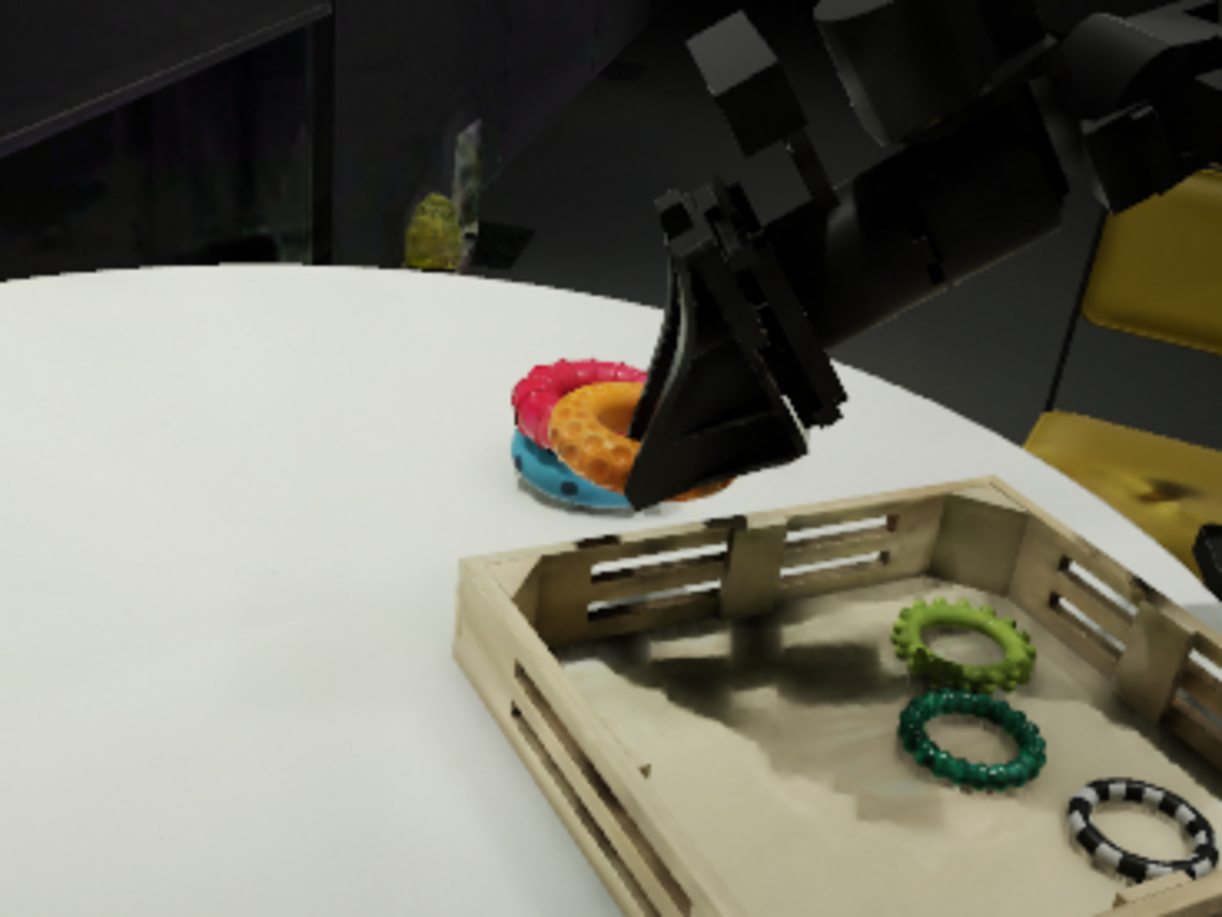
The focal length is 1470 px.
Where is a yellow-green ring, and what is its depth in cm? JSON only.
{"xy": [964, 676], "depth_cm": 67.5}
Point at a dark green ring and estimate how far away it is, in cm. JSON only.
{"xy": [1021, 729], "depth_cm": 64.5}
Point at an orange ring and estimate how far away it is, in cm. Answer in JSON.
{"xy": [579, 420], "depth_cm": 63.7}
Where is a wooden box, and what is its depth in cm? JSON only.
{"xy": [904, 902], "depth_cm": 55.5}
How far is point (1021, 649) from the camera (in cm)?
70.0
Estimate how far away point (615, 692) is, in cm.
65.2
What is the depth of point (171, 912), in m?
0.513
